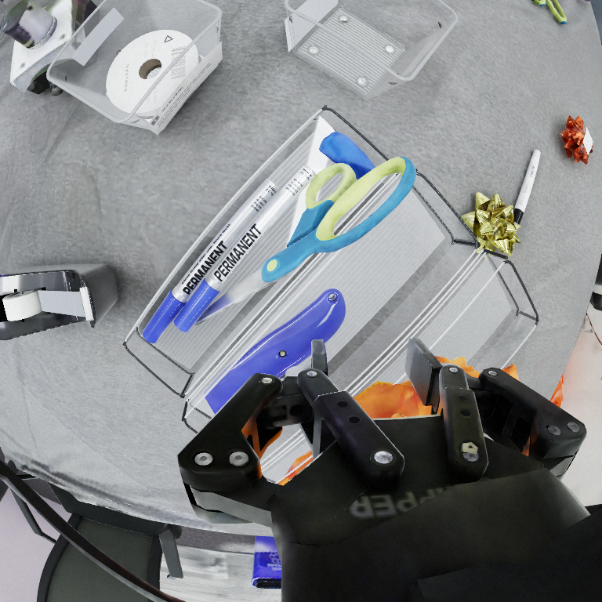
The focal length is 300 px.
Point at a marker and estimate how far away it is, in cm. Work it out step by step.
Location: (233, 257)
Edges: (210, 286), (310, 168)
Span in pixels = sqrt((310 - 210)^2 + (286 - 168)^2) = 155 px
True span ≈ 11.8 cm
Depth = focal length * true span / span in pixels = 300 * 11.8 / 155 = 22.8 cm
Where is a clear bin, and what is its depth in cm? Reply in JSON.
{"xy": [170, 91], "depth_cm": 15.6}
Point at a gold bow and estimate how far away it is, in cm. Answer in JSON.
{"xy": [502, 235], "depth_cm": 24.7}
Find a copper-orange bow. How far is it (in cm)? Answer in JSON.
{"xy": [575, 145], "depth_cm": 22.0}
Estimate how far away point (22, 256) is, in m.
0.213
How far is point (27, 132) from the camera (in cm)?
17.6
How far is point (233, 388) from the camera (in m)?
0.213
